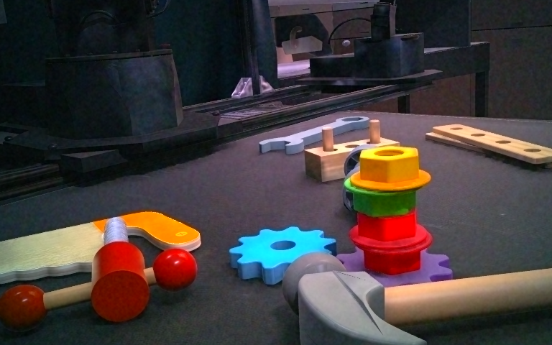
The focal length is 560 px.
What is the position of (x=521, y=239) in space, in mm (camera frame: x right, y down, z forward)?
(128, 35, 292)

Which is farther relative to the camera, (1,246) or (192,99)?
(192,99)

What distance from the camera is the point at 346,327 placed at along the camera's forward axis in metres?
0.172

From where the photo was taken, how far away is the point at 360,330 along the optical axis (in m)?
0.169

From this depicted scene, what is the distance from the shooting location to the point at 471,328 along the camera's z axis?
0.214 m

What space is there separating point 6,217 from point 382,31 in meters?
0.638

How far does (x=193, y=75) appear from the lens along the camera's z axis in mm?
865

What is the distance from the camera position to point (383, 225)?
0.237 meters

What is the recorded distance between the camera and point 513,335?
0.679 feet

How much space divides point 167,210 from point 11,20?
1.439ft

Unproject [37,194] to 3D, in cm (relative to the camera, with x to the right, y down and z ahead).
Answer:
(-20.0, 1.8, 47.0)

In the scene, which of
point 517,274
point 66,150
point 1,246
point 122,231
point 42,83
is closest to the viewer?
point 517,274

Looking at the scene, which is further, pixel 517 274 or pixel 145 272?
pixel 145 272

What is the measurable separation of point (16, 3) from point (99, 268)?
0.558m

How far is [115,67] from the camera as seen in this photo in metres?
0.508

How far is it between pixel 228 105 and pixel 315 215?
0.525 meters

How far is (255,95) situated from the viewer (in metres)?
0.885
